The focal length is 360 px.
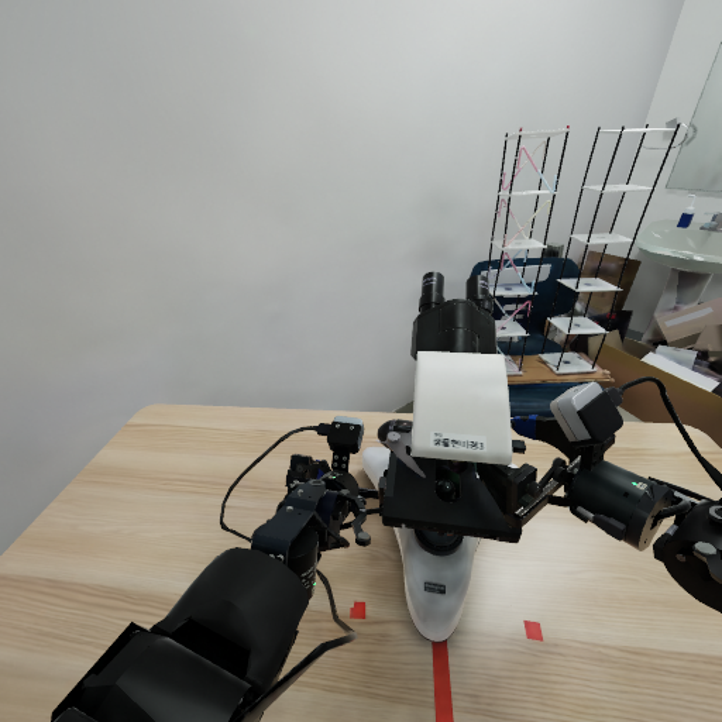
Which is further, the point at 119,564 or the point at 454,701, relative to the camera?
the point at 119,564

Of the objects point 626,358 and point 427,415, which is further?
point 626,358

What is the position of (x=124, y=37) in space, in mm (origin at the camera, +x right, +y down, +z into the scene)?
(-477, -654, 721)

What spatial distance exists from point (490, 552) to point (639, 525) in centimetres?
29.3

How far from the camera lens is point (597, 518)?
0.298 meters

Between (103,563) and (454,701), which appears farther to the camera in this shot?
(103,563)

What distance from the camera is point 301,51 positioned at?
90.4 cm

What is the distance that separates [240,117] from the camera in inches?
35.08

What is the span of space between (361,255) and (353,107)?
43.2cm

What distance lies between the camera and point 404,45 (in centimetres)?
104.3

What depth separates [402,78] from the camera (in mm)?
1082

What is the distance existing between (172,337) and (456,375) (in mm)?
941

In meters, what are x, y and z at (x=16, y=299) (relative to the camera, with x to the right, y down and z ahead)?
(-0.772, -0.137, 0.799)

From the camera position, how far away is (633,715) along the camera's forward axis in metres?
0.375

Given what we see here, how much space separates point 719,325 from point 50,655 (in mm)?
2376

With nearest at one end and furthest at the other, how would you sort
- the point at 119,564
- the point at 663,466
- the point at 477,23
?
the point at 119,564, the point at 663,466, the point at 477,23

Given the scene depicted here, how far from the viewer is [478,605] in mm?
467

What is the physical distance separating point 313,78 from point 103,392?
1.022 metres

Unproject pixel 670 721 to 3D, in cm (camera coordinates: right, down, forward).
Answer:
(32.2, 37.4, 37.1)

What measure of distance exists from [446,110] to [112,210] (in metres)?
1.077

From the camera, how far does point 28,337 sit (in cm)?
84.1

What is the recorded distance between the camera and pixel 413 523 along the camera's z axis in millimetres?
372

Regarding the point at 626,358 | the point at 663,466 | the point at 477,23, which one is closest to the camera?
the point at 663,466
